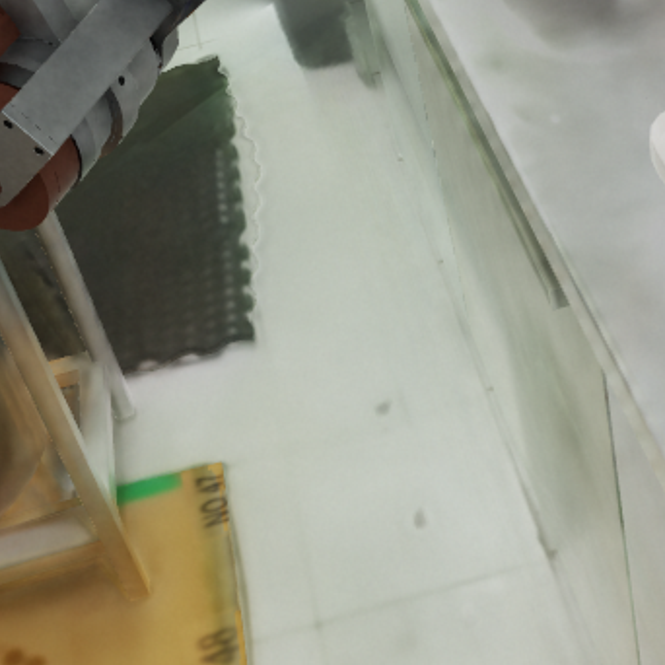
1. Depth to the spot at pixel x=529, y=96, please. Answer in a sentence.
The spot at pixel x=529, y=96 sits about 1018 millimeters away.
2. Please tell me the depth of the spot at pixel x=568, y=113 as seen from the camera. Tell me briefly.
Estimated at 991 millimeters.
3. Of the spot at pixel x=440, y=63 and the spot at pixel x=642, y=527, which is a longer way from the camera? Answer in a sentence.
I think the spot at pixel x=440, y=63.
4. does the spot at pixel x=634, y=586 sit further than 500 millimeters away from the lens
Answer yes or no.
Yes
